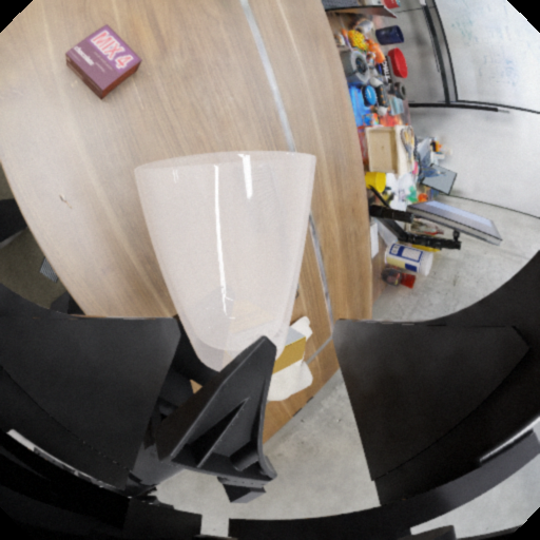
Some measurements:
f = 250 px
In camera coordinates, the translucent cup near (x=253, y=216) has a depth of 3.2 inches.
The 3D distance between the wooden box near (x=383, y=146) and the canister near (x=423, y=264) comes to 22.6 inches.
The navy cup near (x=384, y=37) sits 24.2 inches from the camera.
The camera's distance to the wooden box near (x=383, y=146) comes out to 24.5 inches.
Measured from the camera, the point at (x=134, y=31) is 7.8 inches away.
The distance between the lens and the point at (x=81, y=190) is 9.8 inches.
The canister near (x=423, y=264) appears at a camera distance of 36.9 inches.
